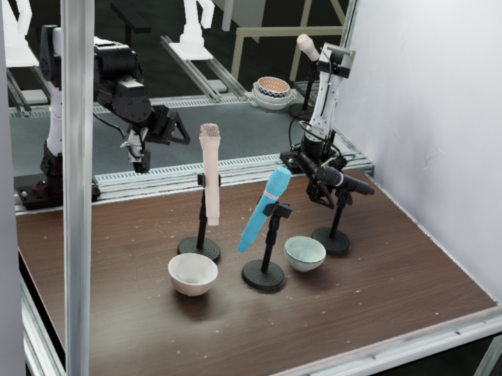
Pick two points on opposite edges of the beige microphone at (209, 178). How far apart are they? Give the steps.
Physical size ≈ 23.5 cm
Edges: (209, 123), (209, 225)
Size in the image = 225 - 123 = 102 px
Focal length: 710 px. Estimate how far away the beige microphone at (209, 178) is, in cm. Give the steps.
Depth = focal length × physical size / size in the image = 710 × 23.5 / 102 = 163.6 cm
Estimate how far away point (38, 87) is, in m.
2.828
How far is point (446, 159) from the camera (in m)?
2.105
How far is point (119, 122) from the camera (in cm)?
223.0
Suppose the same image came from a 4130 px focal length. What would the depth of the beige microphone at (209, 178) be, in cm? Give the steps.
Depth = focal length × physical size / size in the image = 4130 × 23.5 / 102 = 951.5 cm
